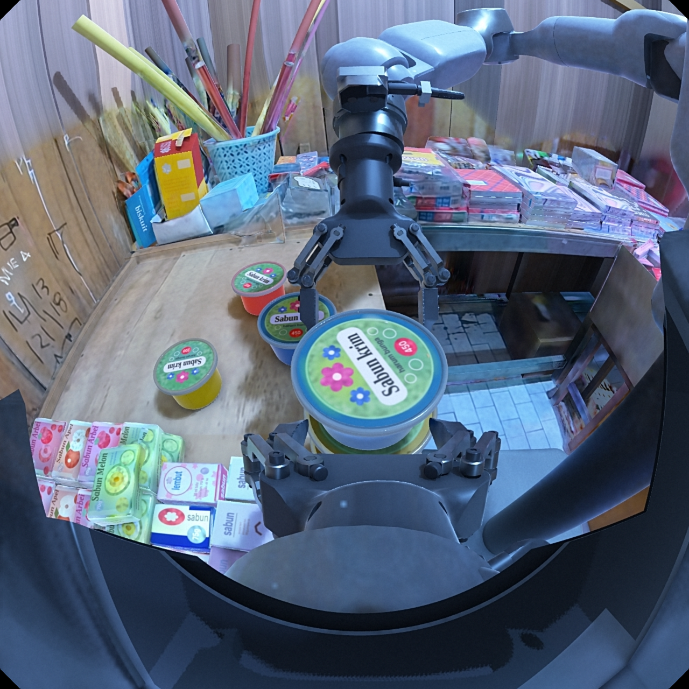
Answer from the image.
Is the point at (x=50, y=134) less than 25 cm out from the lens?
A: Yes B: No
Answer: B: No
Is the point at (x=325, y=335) less than 20 cm out from the lens?
A: Yes B: No
Answer: B: No
Is the point at (x=171, y=398) less than 60 cm out from the lens?
A: Yes B: No
Answer: A: Yes
Is the point at (x=475, y=520) less than 24 cm out from the lens?
A: Yes B: No
Answer: A: Yes
